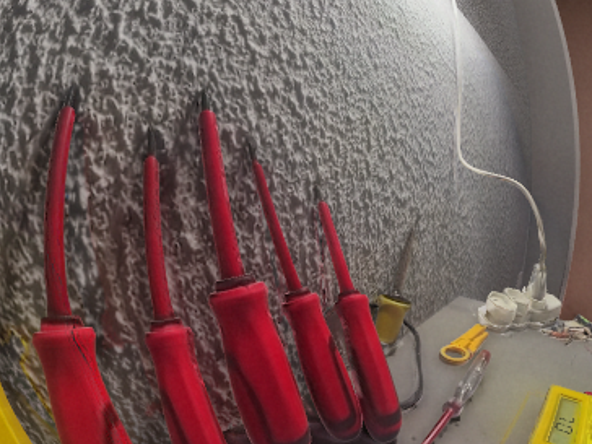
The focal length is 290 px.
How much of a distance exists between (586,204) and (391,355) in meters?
1.80

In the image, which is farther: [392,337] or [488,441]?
[392,337]

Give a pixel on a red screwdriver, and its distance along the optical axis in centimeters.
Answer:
(248, 313), 11.9 centimeters

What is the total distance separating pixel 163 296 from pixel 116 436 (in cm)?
6.1

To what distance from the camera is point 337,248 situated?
0.579ft

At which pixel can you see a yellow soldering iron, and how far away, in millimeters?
(396,306), 234 millimeters

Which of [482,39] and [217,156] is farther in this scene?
[482,39]

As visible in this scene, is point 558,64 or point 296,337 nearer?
point 296,337

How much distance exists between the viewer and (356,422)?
0.420 feet

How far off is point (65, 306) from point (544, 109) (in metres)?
1.32

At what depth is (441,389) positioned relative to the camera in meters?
0.17

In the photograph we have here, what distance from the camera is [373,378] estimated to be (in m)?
0.13

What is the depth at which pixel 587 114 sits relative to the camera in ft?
3.18

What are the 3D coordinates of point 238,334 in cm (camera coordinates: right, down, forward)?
(-2.6, 4.8, 11.7)

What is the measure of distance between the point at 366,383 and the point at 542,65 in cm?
131.1

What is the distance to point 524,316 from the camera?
0.23 meters

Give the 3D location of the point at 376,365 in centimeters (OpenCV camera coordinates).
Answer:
(4.2, 7.7, 13.7)

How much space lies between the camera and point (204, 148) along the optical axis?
136mm

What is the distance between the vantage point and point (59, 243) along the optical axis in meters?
0.08
